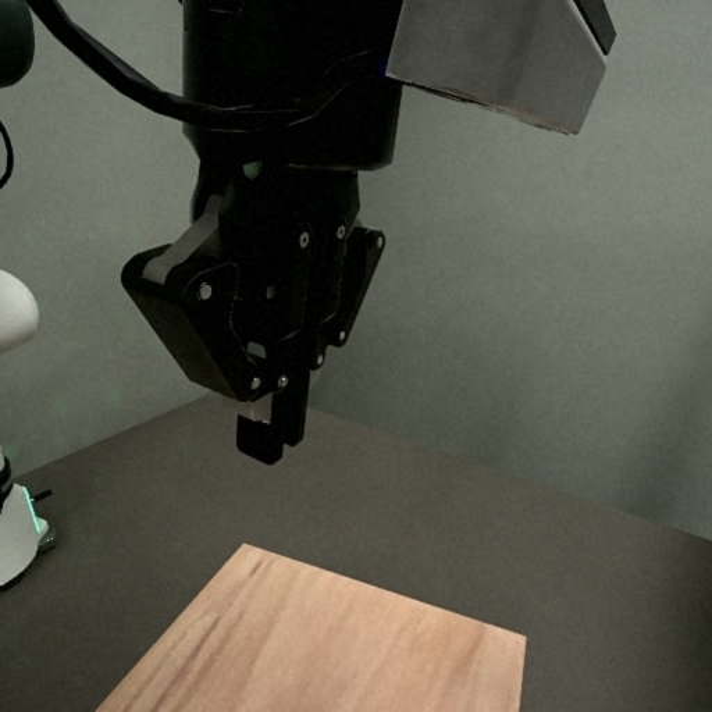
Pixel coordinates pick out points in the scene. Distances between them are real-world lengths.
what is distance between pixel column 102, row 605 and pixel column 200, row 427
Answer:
Approx. 47.9cm
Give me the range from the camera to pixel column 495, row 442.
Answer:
Approx. 208.5cm
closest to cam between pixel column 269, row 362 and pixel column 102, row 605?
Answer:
Pixel column 269, row 362
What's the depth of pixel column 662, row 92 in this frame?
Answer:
Approx. 148.5cm
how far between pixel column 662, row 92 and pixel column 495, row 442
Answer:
Approx. 129.3cm
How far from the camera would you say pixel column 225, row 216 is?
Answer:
Approx. 15.9cm
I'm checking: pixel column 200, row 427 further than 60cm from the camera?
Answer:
Yes
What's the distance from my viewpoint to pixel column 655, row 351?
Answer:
Approx. 167.7cm
